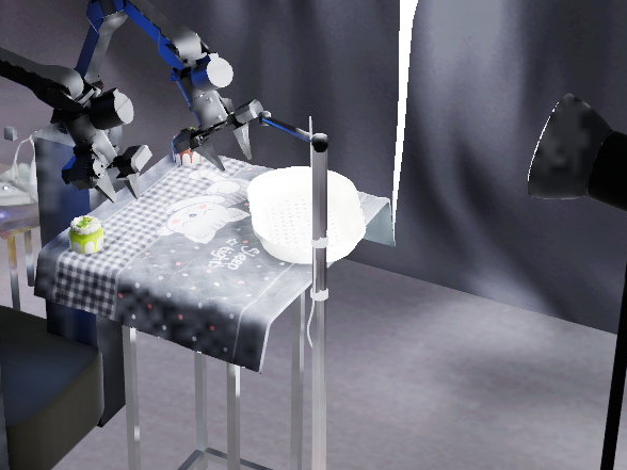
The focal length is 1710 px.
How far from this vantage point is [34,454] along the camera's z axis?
12.279 feet

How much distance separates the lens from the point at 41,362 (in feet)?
12.676

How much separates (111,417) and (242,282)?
1003 mm

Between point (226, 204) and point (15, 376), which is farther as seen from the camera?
point (15, 376)

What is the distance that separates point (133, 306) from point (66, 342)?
2.536 feet

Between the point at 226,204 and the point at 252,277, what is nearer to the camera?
the point at 252,277

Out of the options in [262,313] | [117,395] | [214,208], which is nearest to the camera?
[262,313]

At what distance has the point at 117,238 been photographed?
332.1cm

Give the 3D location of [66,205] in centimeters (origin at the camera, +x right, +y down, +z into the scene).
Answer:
(-54.6, -6.6, 375.4)

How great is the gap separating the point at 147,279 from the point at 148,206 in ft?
0.909

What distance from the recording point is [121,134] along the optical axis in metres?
3.768

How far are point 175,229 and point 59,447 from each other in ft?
2.439

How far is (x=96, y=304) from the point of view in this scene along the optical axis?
3243mm

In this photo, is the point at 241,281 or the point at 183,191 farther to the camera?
the point at 183,191

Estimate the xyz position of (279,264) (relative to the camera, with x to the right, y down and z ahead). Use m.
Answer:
(-0.064, 0.057, 3.252)

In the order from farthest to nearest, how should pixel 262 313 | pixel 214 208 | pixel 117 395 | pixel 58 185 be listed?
pixel 117 395, pixel 58 185, pixel 214 208, pixel 262 313

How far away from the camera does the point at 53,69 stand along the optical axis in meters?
3.079

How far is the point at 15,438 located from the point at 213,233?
720 millimetres

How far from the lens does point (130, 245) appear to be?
10.798 feet

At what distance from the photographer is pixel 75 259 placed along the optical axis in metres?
3.253

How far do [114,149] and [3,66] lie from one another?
0.835 feet

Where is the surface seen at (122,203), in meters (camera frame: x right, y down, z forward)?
(-0.388, -0.065, 3.442)

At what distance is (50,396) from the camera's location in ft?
12.338
